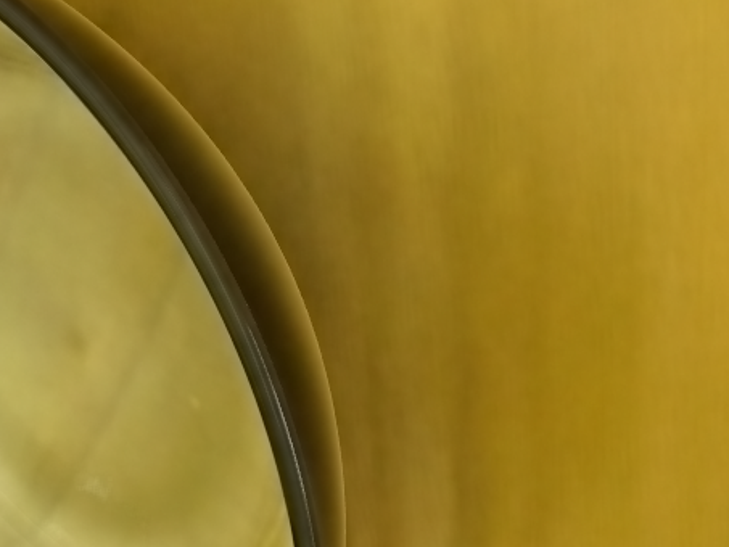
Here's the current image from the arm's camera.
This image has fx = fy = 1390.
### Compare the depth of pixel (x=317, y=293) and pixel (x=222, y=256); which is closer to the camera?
pixel (x=222, y=256)

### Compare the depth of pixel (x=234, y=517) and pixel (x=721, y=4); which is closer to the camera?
pixel (x=721, y=4)

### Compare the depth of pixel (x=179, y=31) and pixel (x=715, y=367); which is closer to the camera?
pixel (x=715, y=367)

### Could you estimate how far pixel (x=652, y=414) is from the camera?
about 241 millimetres

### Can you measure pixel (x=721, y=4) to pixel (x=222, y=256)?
about 82 millimetres

